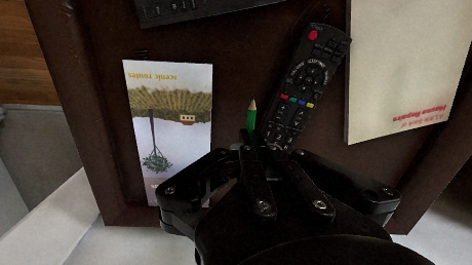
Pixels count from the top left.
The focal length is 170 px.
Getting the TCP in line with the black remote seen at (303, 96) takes 6.6 centimetres to the right and 3.3 centimetres up.
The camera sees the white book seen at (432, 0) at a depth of 16.9 centimetres.
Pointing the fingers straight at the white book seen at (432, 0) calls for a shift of 18.0 centimetres to the right and 12.2 centimetres up.
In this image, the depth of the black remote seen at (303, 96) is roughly 19.4 centimetres.
